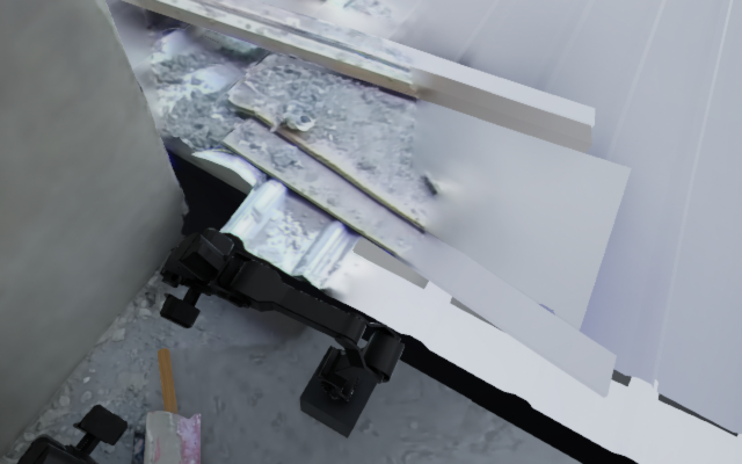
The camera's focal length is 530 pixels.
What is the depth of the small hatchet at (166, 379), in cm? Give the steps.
Actual span: about 16.1 cm
Opposite edges: (163, 349), (170, 411)
Span in pixels = sqrt((170 - 163)^2 + (411 - 349)^2) = 62 px
Distance from the camera = focal length * actual span / span in pixels = 530 * 16.1 / 62 = 137.6 cm
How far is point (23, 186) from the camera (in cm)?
92.9
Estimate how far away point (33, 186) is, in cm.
94.9
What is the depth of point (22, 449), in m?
1.278
